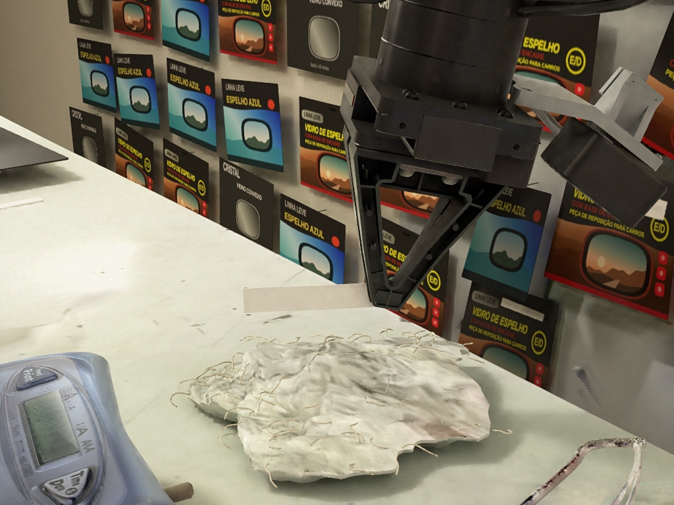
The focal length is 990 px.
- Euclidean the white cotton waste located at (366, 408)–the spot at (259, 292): 0.071 m
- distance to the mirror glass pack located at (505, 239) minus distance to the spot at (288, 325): 1.064 m
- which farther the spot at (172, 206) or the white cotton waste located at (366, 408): the spot at (172, 206)
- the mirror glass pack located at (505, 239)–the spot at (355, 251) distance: 0.512 m
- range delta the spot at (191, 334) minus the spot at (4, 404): 0.188 m
